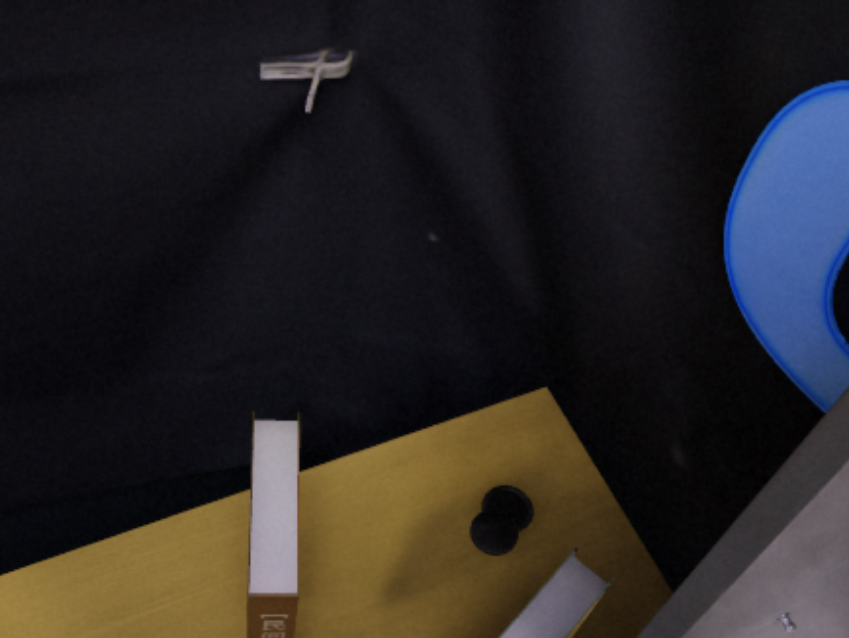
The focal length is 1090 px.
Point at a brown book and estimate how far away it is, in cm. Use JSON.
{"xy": [280, 474], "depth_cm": 92.7}
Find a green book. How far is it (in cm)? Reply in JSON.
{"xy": [550, 613], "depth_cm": 89.0}
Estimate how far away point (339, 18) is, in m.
1.257
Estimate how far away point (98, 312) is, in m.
1.581
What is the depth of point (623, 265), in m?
1.168
